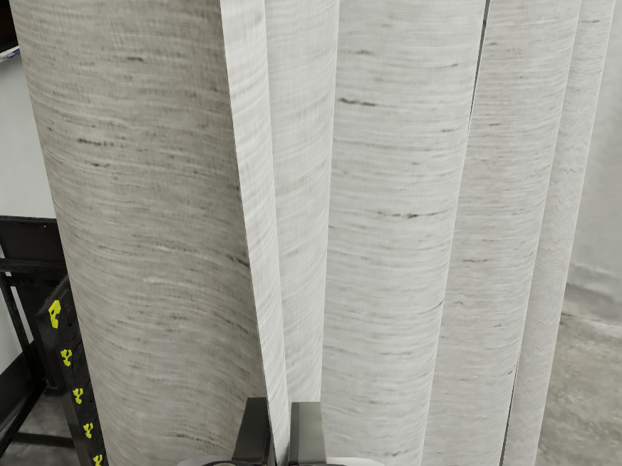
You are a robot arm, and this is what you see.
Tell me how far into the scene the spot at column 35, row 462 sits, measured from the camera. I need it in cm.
The depth is 168.8 centimeters.
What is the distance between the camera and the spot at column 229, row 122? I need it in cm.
Roughly 19.8 centimeters.
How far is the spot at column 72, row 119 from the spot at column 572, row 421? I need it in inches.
I get 75.7 inches.
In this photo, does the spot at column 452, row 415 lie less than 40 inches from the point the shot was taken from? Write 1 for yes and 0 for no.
1
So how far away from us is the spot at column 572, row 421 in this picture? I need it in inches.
Estimated at 72.3 inches.
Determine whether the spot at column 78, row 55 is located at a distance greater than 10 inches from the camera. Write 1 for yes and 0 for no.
0
